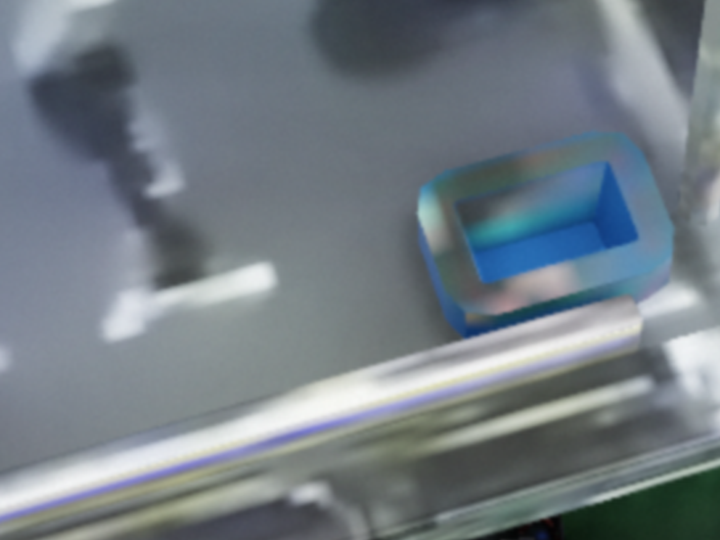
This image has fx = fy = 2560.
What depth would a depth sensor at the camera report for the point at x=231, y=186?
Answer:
about 813 millimeters
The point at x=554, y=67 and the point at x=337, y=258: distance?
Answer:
about 99 millimeters
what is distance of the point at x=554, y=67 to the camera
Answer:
about 831 millimeters
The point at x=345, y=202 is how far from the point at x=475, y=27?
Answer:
about 78 millimeters
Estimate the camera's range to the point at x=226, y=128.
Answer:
about 824 millimeters
